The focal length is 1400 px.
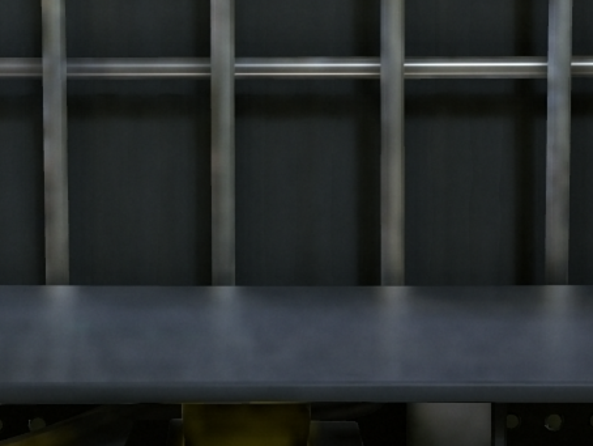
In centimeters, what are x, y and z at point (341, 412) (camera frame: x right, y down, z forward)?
(0.8, 3.2, 24.0)

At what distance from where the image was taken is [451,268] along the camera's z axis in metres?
0.27

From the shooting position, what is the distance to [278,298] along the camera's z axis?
0.765 feet

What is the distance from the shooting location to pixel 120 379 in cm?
15.5

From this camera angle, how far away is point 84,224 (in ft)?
0.88

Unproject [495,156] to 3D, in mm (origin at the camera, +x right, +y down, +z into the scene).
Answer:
(38, -13, 270)

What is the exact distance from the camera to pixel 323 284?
0.892 ft

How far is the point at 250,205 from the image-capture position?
0.885 feet

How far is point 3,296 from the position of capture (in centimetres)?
23.5

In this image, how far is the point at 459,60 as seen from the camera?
25.4 centimetres

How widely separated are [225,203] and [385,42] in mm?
41

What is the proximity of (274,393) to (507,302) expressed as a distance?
0.276 feet

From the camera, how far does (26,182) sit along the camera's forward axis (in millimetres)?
268

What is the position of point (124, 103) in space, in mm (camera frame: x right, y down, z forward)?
(-33, -23, 267)

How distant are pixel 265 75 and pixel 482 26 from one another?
0.147 feet
